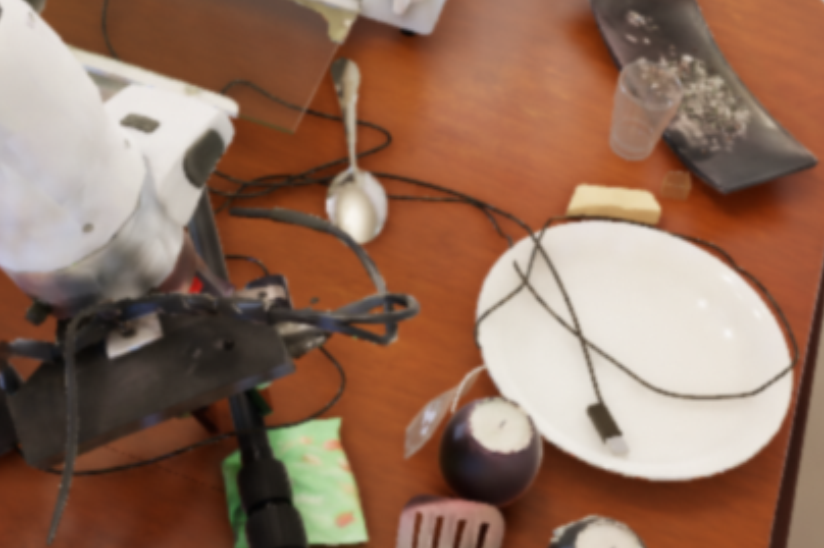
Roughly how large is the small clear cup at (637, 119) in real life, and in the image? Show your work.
Actual span: about 7.7 cm
Edges: (622, 157), (659, 65)
Apparent span = sqrt((659 - 622)^2 + (157 - 65)^2) = 99 px
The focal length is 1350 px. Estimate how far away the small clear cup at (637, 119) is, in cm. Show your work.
Distance from the camera = focal length * actual span / apparent span = 1350 * 7.7 / 99 = 105.0 cm
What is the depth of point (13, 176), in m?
0.56
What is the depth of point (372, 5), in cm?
108.0
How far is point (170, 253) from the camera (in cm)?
65.8
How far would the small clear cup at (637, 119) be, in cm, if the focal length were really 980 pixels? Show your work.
Distance from the camera = focal length * actual span / apparent span = 980 * 7.7 / 99 = 76.2 cm
